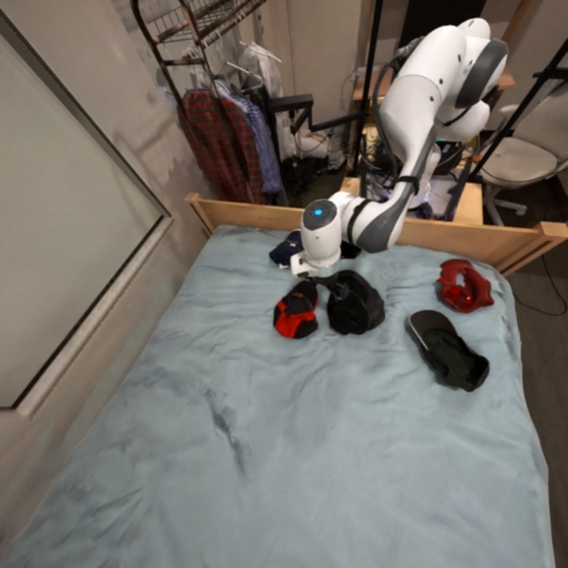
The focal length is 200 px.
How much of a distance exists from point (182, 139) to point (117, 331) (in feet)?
4.453

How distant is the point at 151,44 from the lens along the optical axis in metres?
0.822

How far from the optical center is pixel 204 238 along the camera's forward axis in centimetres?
177.3

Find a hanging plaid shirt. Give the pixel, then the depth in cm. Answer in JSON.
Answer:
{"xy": [214, 134], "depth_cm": 108.1}

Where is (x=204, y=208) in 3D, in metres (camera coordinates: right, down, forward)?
(-0.461, -0.440, 1.137)

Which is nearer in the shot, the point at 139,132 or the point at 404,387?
the point at 404,387

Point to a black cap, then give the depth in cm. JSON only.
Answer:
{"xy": [461, 368], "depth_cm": 66.2}

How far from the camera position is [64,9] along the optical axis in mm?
782

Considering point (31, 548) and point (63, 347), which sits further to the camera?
point (63, 347)

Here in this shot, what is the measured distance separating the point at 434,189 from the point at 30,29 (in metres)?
1.803

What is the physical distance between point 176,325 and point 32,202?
2.595ft

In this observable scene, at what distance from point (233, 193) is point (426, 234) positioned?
3.899ft

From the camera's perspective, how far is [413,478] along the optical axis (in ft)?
1.860

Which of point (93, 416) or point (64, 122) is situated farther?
point (93, 416)

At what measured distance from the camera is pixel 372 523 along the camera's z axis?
534 mm

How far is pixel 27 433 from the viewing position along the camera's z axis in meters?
0.908

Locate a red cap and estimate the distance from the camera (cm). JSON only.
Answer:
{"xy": [476, 288], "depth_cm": 75.0}

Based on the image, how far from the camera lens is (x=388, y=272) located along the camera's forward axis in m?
0.883

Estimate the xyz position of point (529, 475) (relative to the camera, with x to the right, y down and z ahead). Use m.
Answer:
(0.666, 0.519, 0.533)

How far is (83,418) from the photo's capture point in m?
1.118
